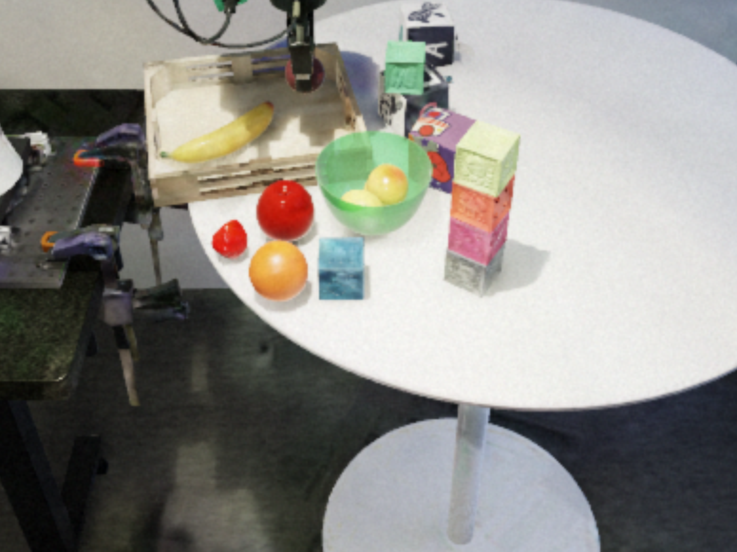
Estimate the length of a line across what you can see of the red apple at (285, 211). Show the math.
Physical size ≈ 7.3 cm
Edges: (256, 211), (314, 211)
Size in pixels = 314 - 256 = 58 px
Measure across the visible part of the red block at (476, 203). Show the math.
Physical size ≈ 7.0 cm
Edges: (450, 203), (510, 203)
Size in pixels = 510 - 450 = 60 px
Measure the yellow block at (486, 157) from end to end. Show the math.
Physical size ≈ 7.3 cm
Edges: (476, 189), (496, 127)
Size in pixels = √((496 - 476)² + (189 - 127)²) = 65 px
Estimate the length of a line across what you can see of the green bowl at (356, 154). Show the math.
Physical size ≈ 14.4 cm
Edges: (317, 183), (428, 183)
Size in pixels = 428 - 317 = 111 px
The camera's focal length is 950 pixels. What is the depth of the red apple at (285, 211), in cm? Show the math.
Depth = focal length · physical size / size in pixels = 950 · 7.3 / 58 = 119.6 cm
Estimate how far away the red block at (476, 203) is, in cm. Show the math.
Depth = focal length · physical size / size in pixels = 950 · 7.0 / 60 = 110.8 cm
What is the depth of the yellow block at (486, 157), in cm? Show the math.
Depth = focal length · physical size / size in pixels = 950 · 7.3 / 65 = 106.7 cm
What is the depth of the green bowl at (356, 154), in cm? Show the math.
Depth = focal length · physical size / size in pixels = 950 · 14.4 / 111 = 123.2 cm
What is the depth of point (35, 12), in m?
2.05
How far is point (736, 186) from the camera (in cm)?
130.7
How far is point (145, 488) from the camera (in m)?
2.16
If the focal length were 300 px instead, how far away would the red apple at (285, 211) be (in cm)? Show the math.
Depth = focal length · physical size / size in pixels = 300 · 7.3 / 58 = 37.8 cm
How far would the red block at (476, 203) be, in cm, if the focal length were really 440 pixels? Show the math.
Depth = focal length · physical size / size in pixels = 440 · 7.0 / 60 = 51.3 cm
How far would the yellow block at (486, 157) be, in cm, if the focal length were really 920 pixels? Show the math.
Depth = focal length · physical size / size in pixels = 920 · 7.3 / 65 = 103.3 cm
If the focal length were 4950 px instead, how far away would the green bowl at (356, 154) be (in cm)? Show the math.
Depth = focal length · physical size / size in pixels = 4950 · 14.4 / 111 = 642.2 cm
